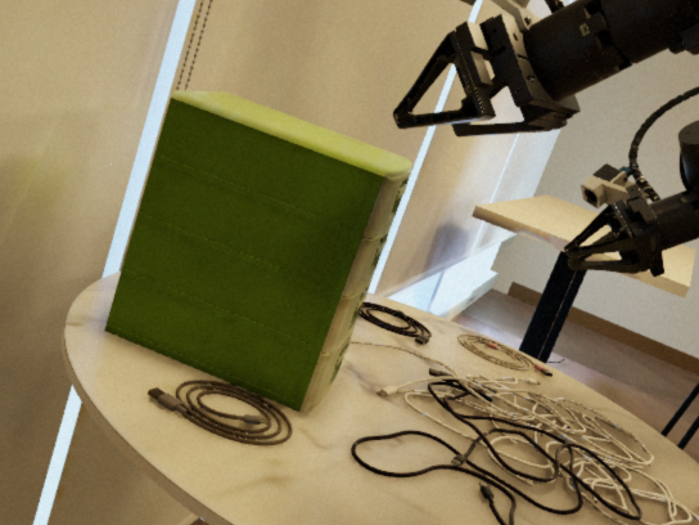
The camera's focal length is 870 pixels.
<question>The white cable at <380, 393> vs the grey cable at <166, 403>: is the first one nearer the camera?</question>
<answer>nope</answer>
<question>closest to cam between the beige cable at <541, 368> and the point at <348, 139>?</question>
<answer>point at <348, 139></answer>
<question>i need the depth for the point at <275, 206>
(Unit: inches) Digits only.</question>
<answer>32.2</answer>
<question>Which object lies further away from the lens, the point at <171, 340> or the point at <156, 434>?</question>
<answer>point at <171, 340></answer>
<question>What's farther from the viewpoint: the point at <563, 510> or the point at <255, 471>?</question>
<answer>point at <563, 510></answer>
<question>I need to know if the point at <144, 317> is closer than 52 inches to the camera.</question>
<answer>yep</answer>
